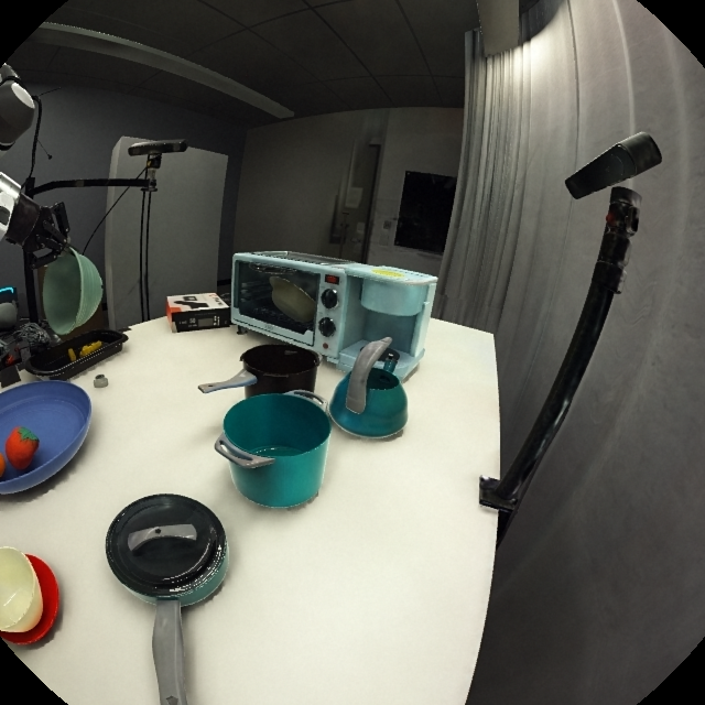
the teal pot located at (271,447) depth from viewpoint: 38.0 cm
camera-to-green bowl located at (64,274) distance: 43.1 cm
point (347,604) distance from lens: 20.3 cm
the black tray located at (57,358) z distance from camera: 46.8 cm
depth reading for the small black pot located at (273,362): 50.3 cm
lens-to-small frying pan located at (165,643) distance: 11.7 cm
the black tray located at (57,358)–the teal kettle located at (355,399) distance: 65.5 cm
